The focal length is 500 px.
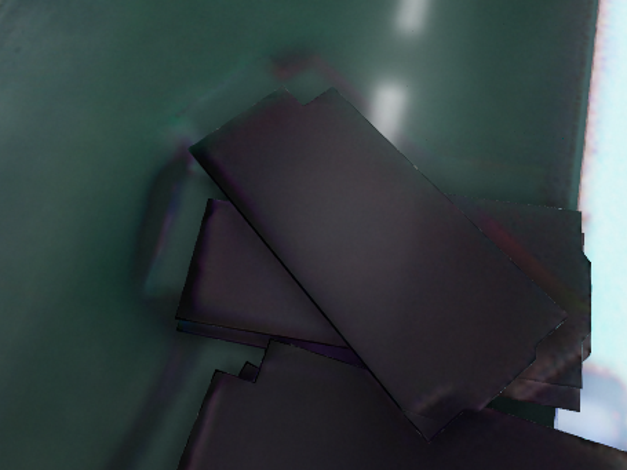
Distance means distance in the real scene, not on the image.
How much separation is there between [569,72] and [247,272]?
15.9cm

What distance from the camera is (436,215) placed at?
7.22 inches

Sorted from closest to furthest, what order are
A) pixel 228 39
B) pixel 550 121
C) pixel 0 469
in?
pixel 0 469 → pixel 550 121 → pixel 228 39

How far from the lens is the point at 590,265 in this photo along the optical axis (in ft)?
0.579

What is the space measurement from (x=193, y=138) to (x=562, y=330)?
15.9cm

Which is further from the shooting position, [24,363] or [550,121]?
[550,121]

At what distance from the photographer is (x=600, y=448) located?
0.504 feet

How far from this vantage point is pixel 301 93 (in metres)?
0.217

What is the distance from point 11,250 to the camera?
0.652 ft

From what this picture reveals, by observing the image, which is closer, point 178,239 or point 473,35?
point 178,239

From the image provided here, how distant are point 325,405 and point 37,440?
10.1cm

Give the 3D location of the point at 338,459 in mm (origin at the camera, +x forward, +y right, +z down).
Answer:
(155, 8, 70)

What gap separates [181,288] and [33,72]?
0.130m

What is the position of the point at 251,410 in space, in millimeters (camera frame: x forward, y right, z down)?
(162, -20, 57)

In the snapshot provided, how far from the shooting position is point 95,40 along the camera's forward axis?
9.27 inches

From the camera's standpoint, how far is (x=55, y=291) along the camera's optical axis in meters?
0.191

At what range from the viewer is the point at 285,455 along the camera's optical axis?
15.6 cm

